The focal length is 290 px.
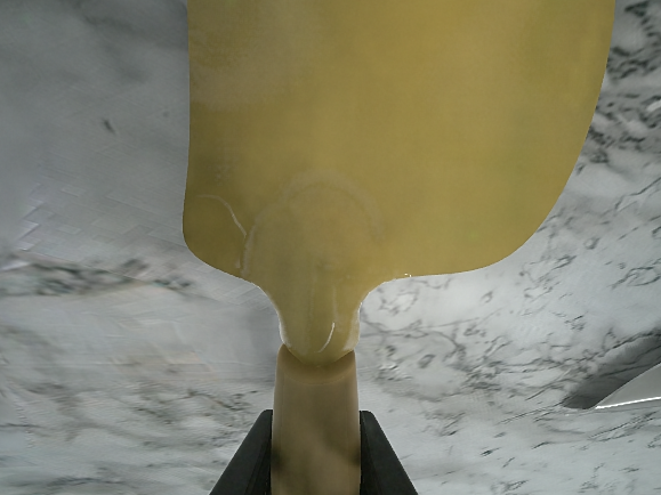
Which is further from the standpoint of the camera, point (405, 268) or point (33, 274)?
point (33, 274)

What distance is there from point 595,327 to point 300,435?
137mm

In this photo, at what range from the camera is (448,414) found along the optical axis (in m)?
0.15

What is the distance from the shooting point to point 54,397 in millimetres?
151

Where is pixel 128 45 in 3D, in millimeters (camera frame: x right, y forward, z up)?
(-61, 87, 61)

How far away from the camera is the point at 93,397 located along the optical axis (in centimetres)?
15.1

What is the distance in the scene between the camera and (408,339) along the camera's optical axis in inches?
5.26

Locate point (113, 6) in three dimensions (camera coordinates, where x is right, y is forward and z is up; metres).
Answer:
(-0.063, 0.084, 0.070)

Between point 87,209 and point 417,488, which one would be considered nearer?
point 87,209

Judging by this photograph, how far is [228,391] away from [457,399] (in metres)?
0.12

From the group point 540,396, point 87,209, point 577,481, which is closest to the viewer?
point 87,209

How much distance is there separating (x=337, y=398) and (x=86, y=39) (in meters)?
0.12

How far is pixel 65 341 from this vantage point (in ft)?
0.44

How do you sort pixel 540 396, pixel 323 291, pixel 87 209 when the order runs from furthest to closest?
pixel 540 396, pixel 87 209, pixel 323 291

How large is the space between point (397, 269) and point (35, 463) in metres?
0.26

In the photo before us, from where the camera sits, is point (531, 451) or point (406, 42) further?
point (531, 451)

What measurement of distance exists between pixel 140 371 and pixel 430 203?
0.16 metres

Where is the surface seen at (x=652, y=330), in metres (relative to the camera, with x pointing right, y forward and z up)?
(0.137, 0.131, -0.035)

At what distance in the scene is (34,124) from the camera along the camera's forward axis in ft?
0.32

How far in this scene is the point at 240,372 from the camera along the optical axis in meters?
0.14

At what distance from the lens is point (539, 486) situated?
0.18 meters

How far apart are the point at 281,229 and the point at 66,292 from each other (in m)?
0.12

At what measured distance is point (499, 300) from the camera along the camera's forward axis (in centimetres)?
12.5
